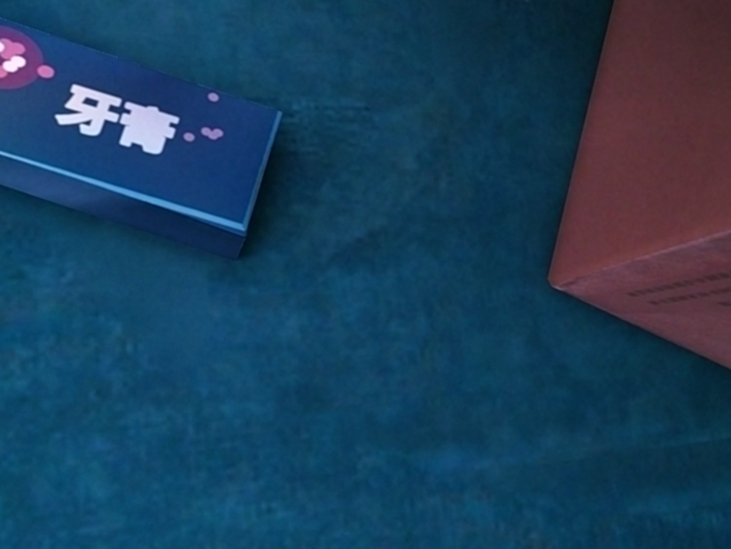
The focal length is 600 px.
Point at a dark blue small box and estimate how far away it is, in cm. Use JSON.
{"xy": [112, 157], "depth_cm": 21.1}
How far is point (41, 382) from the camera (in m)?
0.223
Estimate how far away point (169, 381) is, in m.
0.233
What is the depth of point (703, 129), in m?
0.215
